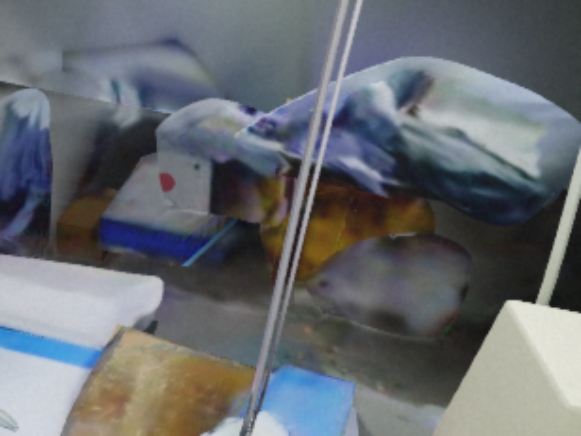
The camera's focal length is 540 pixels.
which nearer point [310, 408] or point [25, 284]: point [310, 408]
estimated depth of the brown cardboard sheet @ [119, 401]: 936 mm
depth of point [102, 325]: 1151 mm
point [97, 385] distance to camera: 956 mm
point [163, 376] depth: 1027 mm
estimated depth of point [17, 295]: 1206 mm
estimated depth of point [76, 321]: 1152 mm
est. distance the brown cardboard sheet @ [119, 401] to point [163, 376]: 111 mm
